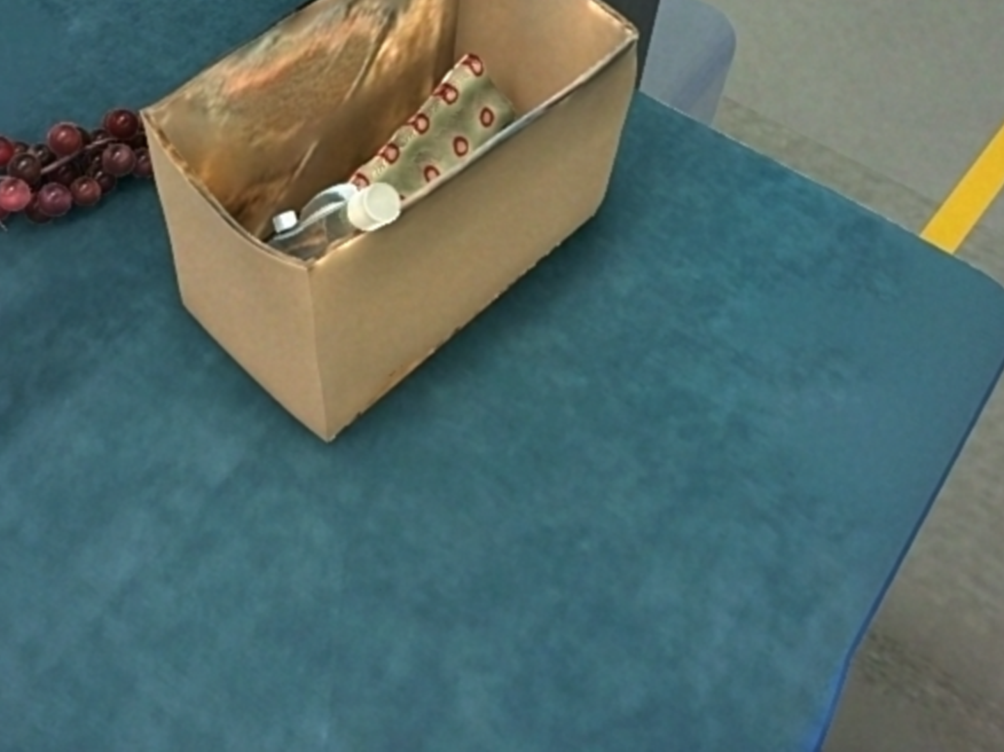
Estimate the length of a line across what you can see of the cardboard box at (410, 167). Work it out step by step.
True size ≈ 20.7 cm
Edges: (280, 16), (510, 284)
Size in pixels = √((510 - 280)² + (284 - 16)²) = 353 px
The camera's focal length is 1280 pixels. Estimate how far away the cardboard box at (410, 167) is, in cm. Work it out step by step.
Depth = focal length × true size / size in pixels = 1280 × 20.7 / 353 = 75.1 cm
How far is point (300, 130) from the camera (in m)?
0.736
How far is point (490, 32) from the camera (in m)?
0.781
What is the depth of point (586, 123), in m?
0.698
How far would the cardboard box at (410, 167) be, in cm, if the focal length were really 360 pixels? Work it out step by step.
Depth = focal length × true size / size in pixels = 360 × 20.7 / 353 = 21.1 cm
